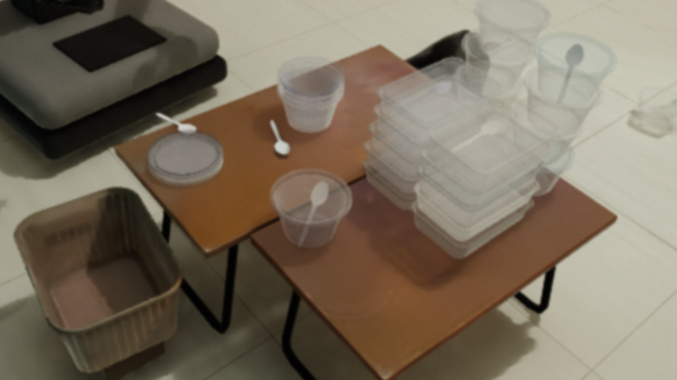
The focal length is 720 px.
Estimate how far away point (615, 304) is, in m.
1.389
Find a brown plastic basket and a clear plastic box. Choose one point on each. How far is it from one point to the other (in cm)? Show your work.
Brown plastic basket: pixel (102, 258), depth: about 127.7 cm
Clear plastic box: pixel (425, 200), depth: about 105.9 cm
Difference in the image plane: about 56.6 cm
Depth difference = 127.7 - 105.9 = 21.8 cm
Distance = sqrt(difference in the image plane^2 + depth difference^2) = sqrt(56.6^2 + 21.8^2) = 60.7 cm
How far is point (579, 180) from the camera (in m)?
1.671
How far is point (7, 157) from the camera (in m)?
1.585
